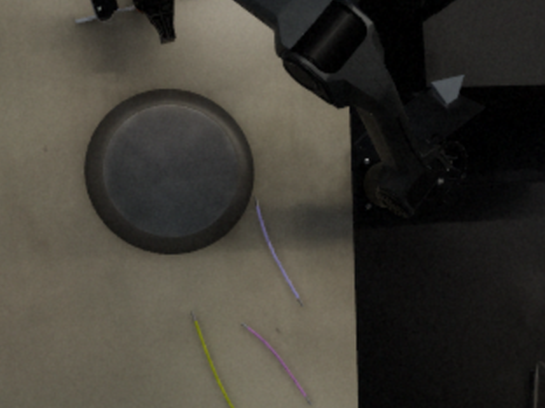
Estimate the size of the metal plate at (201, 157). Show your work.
Actual size ≈ 25.1 cm
Edges: (109, 111), (229, 231)
Size in pixels = √((229 − 109)² + (231 − 111)²) = 170 px
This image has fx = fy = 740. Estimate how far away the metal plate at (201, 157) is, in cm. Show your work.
Depth = focal length × actual size ÷ size in pixels = 740 × 25.1 ÷ 170 = 109.3 cm
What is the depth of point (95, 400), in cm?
110.5
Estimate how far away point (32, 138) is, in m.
1.076
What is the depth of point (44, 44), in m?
1.077
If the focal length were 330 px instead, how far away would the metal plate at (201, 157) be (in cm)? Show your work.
Depth = focal length × actual size ÷ size in pixels = 330 × 25.1 ÷ 170 = 48.7 cm
